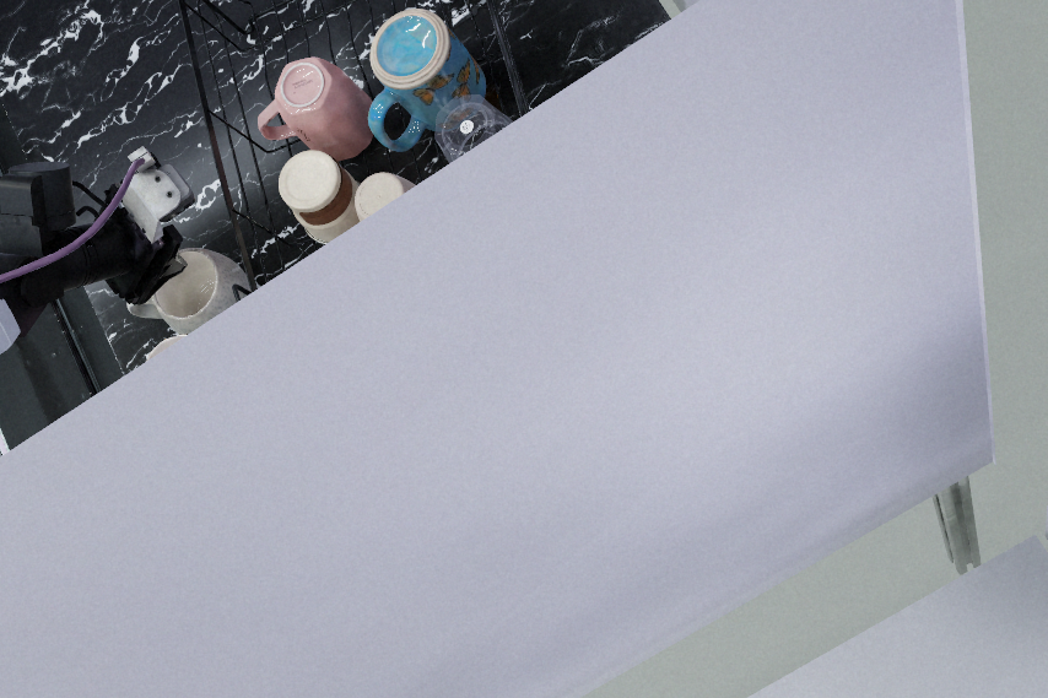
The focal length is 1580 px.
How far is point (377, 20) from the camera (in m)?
1.743
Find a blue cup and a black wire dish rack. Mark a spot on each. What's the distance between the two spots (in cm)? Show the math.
Blue cup: pixel (421, 63), depth ≈ 155.2 cm
Black wire dish rack: pixel (190, 47), depth ≈ 163.1 cm
Offset across the image ≈ 24.1 cm
Depth offset = 163.1 - 155.2 = 7.9 cm
Total distance = √(offset across the image² + depth offset²) = √(24.1² + 7.9²) = 25.4 cm
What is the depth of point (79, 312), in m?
1.815
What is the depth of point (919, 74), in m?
0.716
